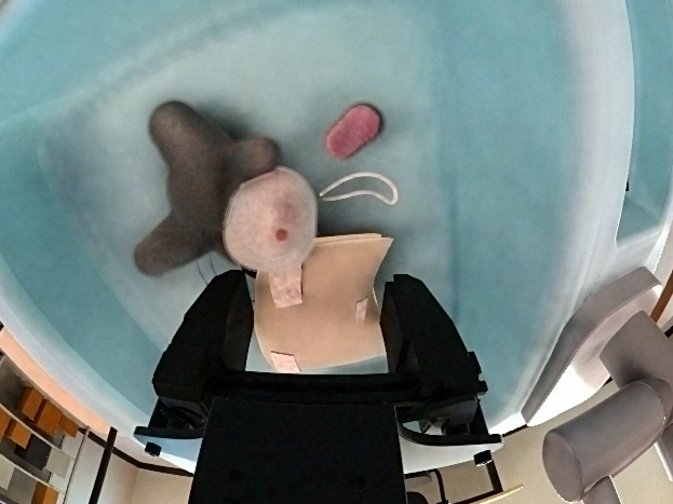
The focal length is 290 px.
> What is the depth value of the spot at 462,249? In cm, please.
11.4 cm
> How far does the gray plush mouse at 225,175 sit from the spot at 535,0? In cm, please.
8.8 cm
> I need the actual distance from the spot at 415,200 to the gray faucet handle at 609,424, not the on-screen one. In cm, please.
10.2 cm
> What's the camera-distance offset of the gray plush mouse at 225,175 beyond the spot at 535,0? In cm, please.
4.1 cm
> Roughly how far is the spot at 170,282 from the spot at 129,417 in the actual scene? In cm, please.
7.0 cm
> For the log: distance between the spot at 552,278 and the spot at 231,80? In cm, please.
11.4 cm
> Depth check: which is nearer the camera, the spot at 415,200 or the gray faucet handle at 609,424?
the gray faucet handle at 609,424
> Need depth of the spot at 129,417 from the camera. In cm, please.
9.8 cm
